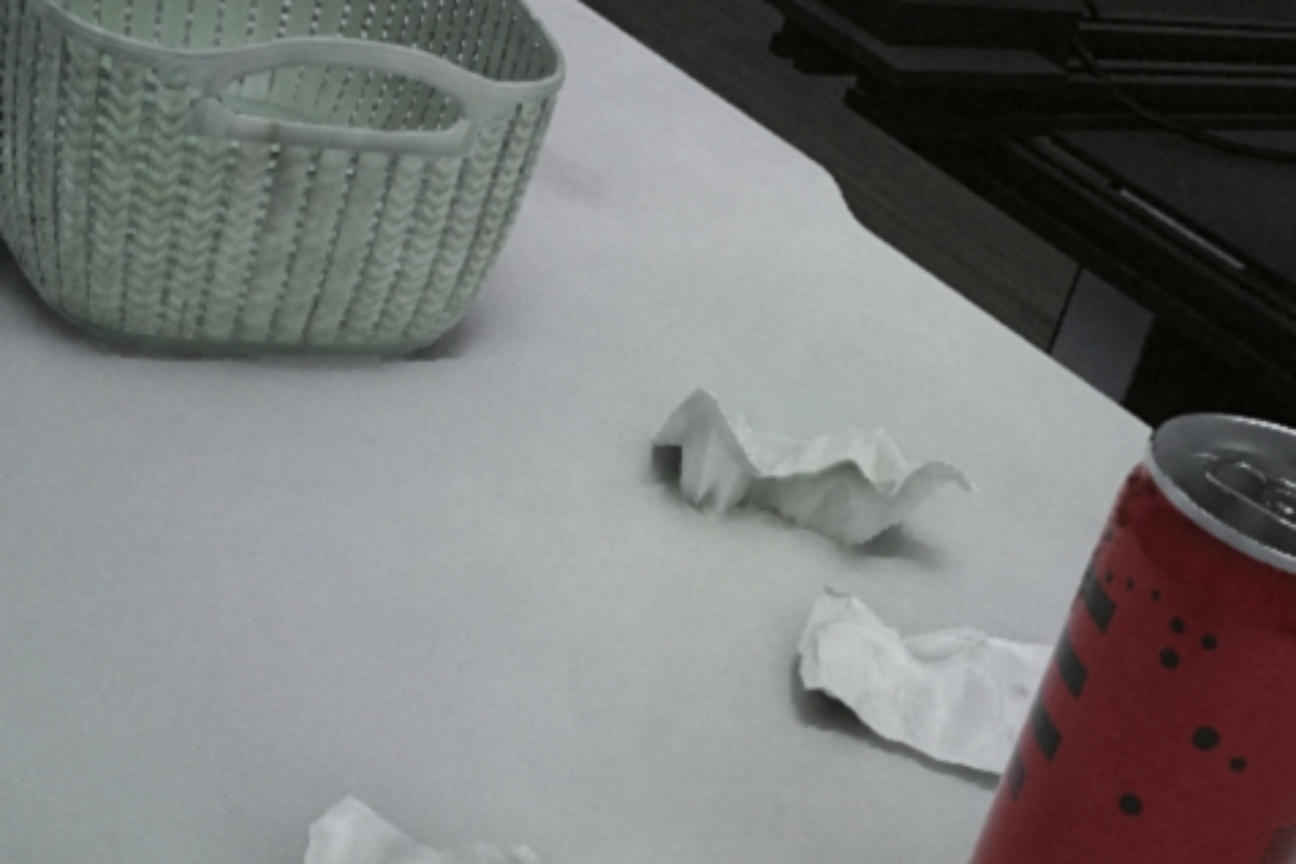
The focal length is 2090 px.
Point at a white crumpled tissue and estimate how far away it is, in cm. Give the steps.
Pixel: (851, 504)
Edge pixels: (649, 441), (923, 500)
Size in pixels = √((923 − 649)² + (500 − 441)²) = 280 px
Physical size ≈ 8.0 cm
Depth = focal length × physical size / size in pixels = 2090 × 8.0 / 280 = 59.7 cm
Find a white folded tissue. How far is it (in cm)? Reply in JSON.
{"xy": [941, 705], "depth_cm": 52.8}
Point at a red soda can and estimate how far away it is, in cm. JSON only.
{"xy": [1262, 661], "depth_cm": 34.4}
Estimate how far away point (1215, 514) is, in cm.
35.3
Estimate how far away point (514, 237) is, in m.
0.72
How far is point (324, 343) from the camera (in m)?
0.60
